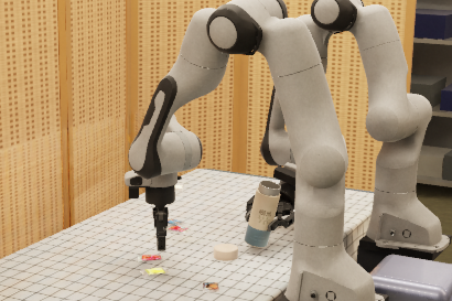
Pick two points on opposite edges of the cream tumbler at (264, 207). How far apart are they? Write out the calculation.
Actual size ≈ 17.6 cm
Opposite edges: (254, 246), (271, 181)
Size in pixels = sqrt((271 - 254)^2 + (246 - 181)^2) = 67 px
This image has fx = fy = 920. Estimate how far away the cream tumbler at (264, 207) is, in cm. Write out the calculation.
Distance = focal length * actual size / size in pixels = 920 * 17.6 / 67 = 241.7 cm
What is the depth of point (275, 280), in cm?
221.1
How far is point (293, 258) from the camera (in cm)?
203.5
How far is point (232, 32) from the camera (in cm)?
186.5
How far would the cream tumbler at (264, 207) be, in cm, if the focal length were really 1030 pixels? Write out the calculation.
Distance = focal length * actual size / size in pixels = 1030 * 17.6 / 67 = 270.6 cm
